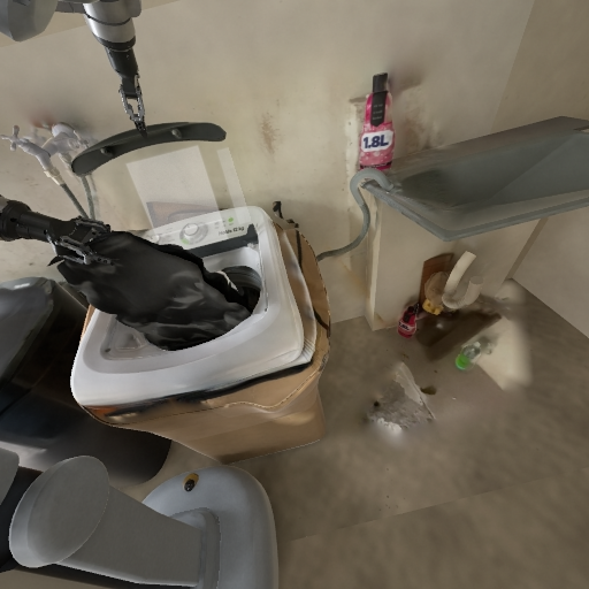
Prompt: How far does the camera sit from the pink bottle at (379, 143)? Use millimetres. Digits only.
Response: 803

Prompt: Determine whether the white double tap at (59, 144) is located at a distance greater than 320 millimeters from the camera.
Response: yes

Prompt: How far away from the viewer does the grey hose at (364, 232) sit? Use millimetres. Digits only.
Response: 943

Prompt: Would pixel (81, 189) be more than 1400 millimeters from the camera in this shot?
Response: no

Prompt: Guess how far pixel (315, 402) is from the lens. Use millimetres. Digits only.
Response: 900

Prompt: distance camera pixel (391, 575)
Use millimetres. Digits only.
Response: 865

